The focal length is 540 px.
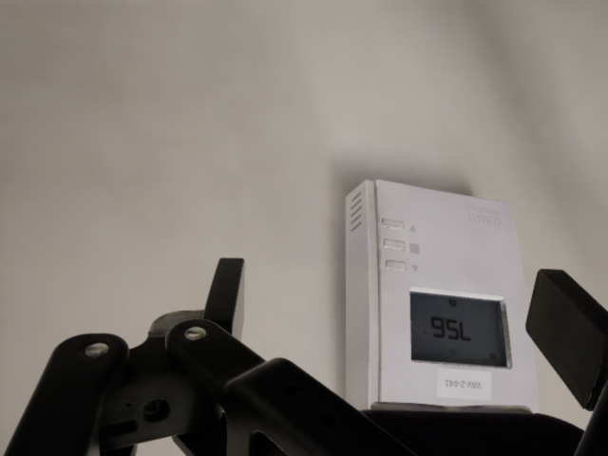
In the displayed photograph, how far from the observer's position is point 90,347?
0.106 meters

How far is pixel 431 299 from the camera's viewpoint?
0.804 feet

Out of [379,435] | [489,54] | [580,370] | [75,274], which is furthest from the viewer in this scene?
[489,54]

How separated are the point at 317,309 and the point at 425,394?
5.9 cm

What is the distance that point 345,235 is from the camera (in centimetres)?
26.8

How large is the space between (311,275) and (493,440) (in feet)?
0.542

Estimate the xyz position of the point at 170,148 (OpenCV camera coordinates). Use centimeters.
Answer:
(-6.3, -3.8, 25.6)

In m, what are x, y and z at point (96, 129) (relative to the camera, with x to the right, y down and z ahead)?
(-0.095, -0.045, 0.249)

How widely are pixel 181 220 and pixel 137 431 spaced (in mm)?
143

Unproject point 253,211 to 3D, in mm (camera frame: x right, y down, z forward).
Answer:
(-24, -8, 257)

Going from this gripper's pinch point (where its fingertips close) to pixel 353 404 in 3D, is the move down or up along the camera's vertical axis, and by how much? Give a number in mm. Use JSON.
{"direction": "down", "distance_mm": 60}

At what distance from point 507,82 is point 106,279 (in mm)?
271

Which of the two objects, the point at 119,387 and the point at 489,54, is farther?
the point at 489,54

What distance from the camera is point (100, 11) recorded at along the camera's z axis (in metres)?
0.273

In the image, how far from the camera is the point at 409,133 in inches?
12.02

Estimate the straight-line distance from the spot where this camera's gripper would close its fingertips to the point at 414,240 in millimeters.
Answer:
80

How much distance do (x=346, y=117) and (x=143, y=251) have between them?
13.2cm

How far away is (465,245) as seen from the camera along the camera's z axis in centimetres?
25.6

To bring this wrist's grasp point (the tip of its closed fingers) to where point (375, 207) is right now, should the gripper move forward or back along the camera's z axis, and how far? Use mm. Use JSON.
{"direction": "forward", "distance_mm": 78}

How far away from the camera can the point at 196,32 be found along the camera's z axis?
0.287m

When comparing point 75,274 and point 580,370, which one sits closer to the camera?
point 580,370

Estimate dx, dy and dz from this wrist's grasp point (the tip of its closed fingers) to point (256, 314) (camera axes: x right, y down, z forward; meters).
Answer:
(-0.046, 0.024, 0.065)

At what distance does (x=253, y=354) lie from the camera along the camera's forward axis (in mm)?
105

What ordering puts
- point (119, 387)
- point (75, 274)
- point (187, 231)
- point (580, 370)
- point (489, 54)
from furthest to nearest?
1. point (489, 54)
2. point (187, 231)
3. point (75, 274)
4. point (580, 370)
5. point (119, 387)

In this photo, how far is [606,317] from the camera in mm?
132

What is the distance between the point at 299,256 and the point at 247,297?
33mm

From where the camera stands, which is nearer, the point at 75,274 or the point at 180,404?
the point at 180,404
